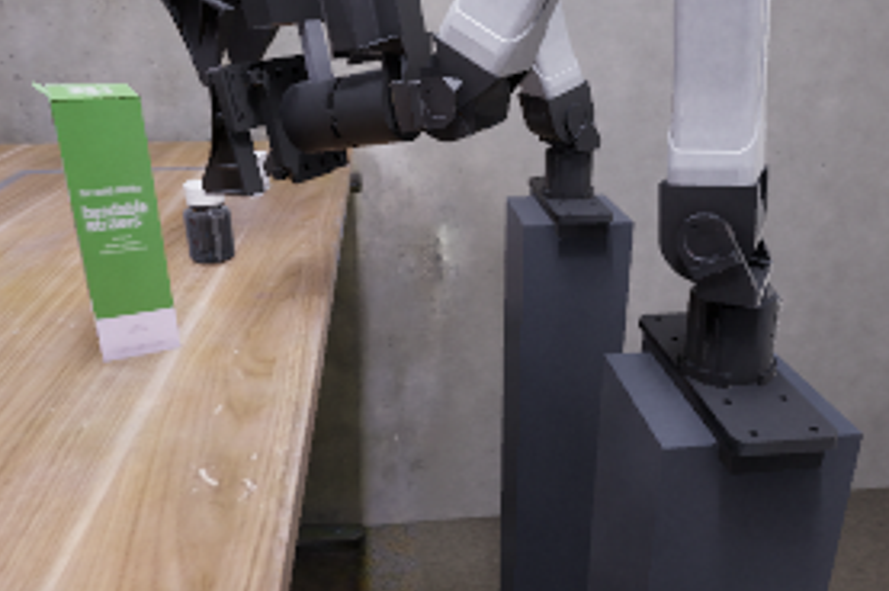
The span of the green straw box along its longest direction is 20.6 cm.
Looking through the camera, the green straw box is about 55.8 cm away.
